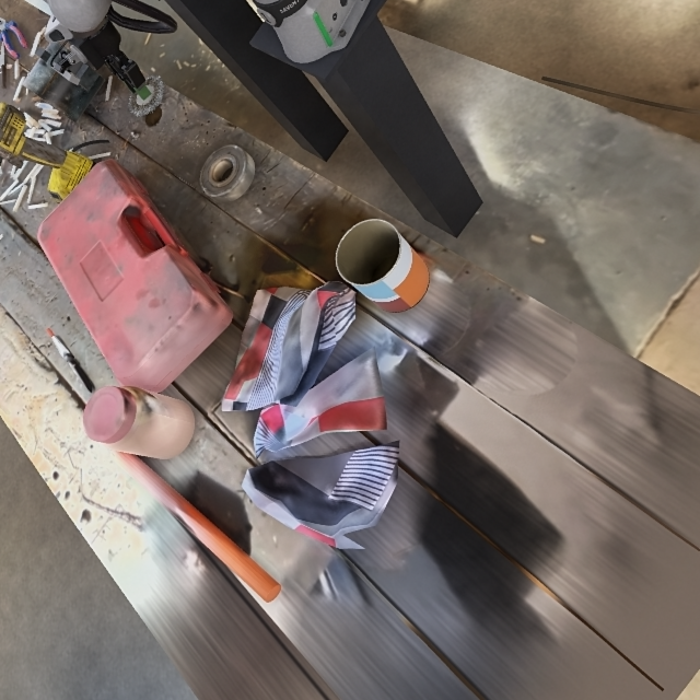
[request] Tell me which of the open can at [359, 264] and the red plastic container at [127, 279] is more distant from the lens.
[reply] The red plastic container.
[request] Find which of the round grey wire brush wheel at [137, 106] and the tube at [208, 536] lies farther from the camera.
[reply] The round grey wire brush wheel.
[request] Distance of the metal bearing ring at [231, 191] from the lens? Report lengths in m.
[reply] Roughly 1.25 meters.
